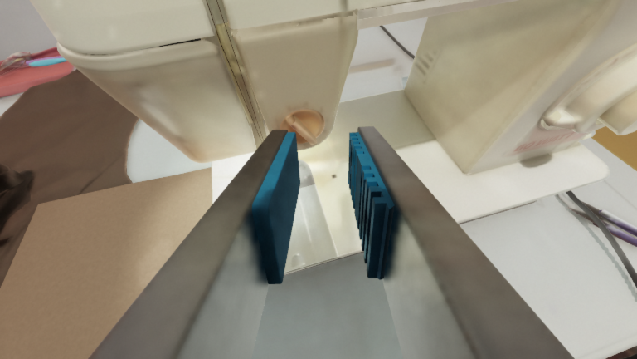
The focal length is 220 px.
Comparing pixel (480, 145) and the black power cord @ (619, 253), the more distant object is the black power cord @ (619, 253).
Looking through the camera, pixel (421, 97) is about 24.8 centimeters away.
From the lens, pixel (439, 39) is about 19.7 centimeters away.
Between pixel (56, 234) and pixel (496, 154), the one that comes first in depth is pixel (496, 154).
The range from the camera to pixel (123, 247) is 25.5 centimeters.
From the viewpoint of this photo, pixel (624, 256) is 22.5 centimeters away.
